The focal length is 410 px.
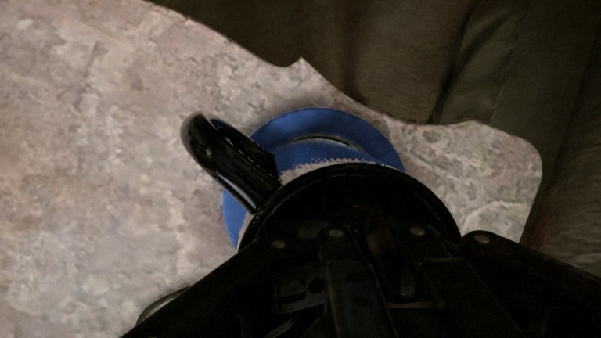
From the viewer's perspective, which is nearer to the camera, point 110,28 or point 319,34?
point 110,28

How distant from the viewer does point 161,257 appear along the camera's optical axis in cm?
25.6

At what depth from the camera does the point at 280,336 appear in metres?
0.15

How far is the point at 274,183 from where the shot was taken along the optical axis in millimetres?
143

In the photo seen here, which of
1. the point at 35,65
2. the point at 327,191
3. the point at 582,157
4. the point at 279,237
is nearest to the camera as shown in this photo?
the point at 279,237

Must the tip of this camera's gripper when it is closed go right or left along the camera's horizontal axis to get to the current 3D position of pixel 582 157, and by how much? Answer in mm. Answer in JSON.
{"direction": "right", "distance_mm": 167}

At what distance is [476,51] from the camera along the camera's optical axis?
73.1cm

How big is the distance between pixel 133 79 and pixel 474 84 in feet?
2.06

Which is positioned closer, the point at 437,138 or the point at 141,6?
the point at 141,6

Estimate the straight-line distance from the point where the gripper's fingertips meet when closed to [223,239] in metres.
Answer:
0.11

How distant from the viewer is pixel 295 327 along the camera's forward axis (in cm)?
16.8

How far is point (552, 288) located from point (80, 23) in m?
0.25

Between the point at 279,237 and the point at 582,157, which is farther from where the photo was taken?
the point at 582,157

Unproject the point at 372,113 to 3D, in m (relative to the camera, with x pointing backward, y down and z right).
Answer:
(-0.255, -0.034, 0.045)

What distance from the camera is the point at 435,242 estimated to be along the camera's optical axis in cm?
12.3

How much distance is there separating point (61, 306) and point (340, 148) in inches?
8.11

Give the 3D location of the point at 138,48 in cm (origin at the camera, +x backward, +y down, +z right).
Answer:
(-23.6, -7.0, -9.3)

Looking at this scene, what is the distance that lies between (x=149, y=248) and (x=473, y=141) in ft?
0.71

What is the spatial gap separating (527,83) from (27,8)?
23.00 inches

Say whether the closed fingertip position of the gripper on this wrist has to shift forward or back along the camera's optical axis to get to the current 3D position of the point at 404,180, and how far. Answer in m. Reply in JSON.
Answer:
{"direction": "back", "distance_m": 0.038}

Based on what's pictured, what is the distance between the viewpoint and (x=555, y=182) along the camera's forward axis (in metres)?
0.30

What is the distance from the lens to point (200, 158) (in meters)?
0.14

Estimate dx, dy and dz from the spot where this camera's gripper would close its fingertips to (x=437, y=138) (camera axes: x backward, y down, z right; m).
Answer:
(-0.087, -0.037, 0.066)

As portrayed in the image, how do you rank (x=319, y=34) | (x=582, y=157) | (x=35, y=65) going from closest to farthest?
(x=35, y=65)
(x=582, y=157)
(x=319, y=34)

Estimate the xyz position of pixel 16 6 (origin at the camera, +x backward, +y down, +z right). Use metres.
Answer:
(-0.226, -0.090, -0.157)

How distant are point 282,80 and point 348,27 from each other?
590mm

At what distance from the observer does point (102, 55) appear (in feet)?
0.77
